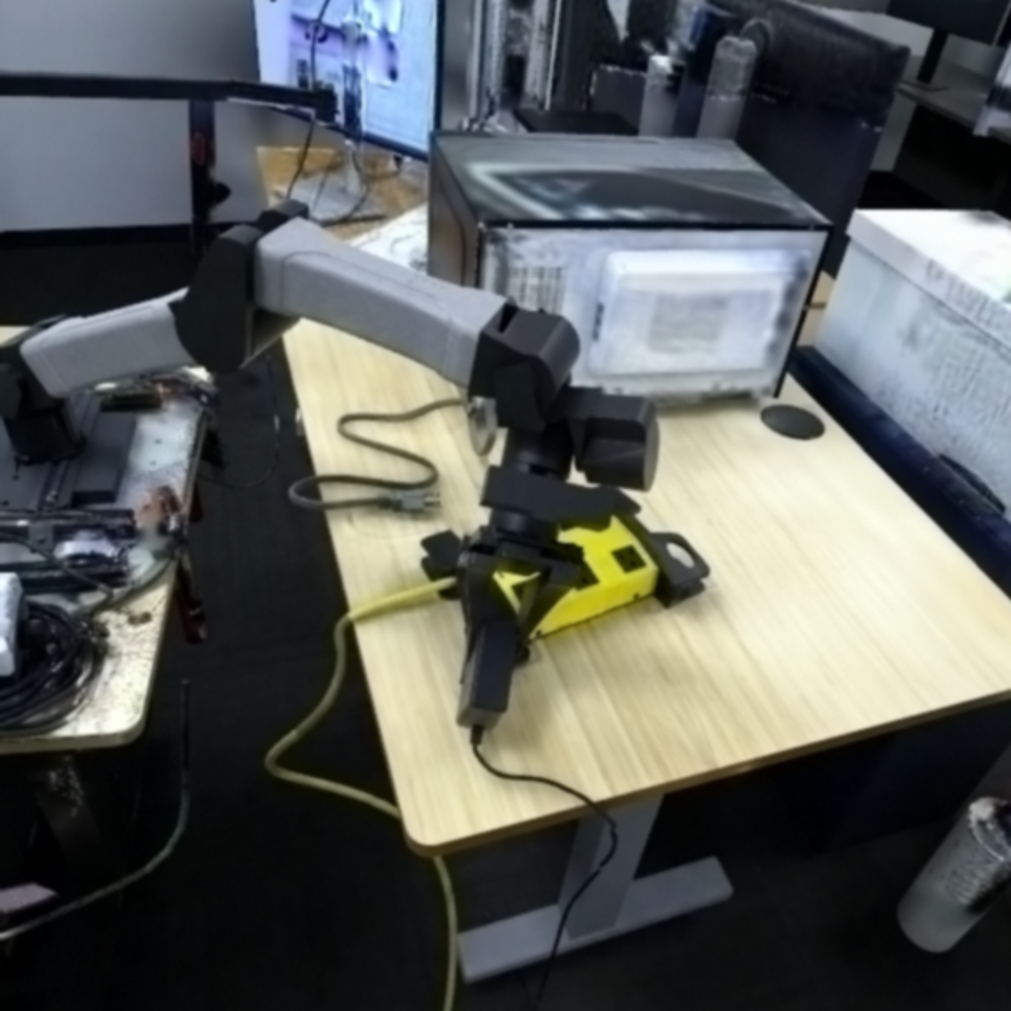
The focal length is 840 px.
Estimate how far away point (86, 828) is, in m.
1.22
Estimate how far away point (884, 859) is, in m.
1.62
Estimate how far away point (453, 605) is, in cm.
81.2
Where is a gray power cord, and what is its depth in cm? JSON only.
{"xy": [365, 442], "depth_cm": 97.9}
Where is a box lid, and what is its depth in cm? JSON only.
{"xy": [964, 245], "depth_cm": 128.0}
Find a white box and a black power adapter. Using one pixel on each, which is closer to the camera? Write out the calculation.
White box: at (990, 402), depth ~ 115.7 cm
Black power adapter: at (489, 685), depth ~ 64.7 cm
Depths: 64.7 < 115.7
Answer: black power adapter
